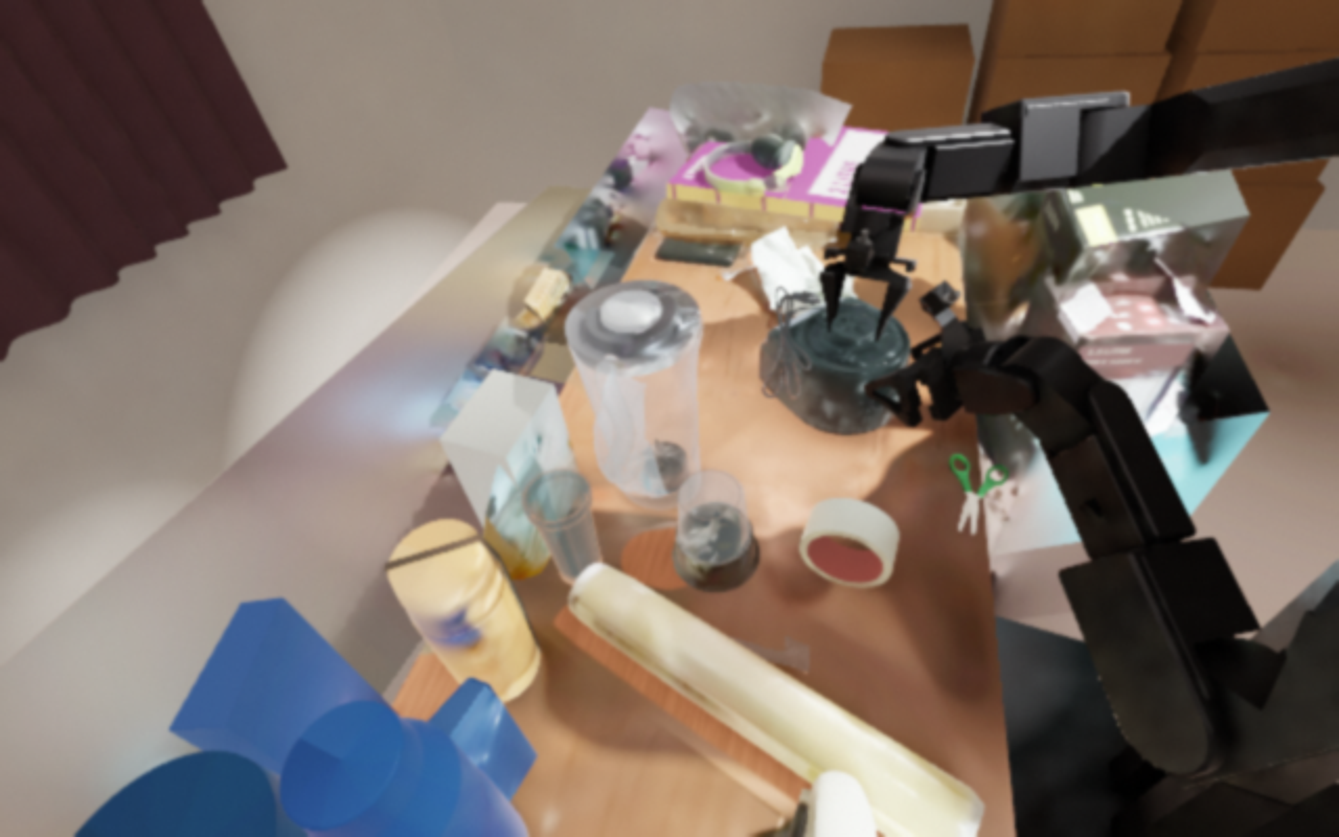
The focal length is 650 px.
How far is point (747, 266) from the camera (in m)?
1.17
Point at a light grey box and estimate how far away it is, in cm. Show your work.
Position in the image: (532, 415)
Edges: (452, 466), (560, 408)
Apparent size = √((560 - 452)² + (466 - 408)²) = 123 px
Actual size ≈ 13.3 cm
Depth = focal length × actual size / apparent size = 650 × 13.3 / 123 = 70.3 cm
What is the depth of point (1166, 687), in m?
0.50
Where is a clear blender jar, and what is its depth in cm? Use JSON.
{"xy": [626, 333], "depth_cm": 64.5}
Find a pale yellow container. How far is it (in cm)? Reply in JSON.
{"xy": [501, 660], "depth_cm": 59.7}
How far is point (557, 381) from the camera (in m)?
2.10
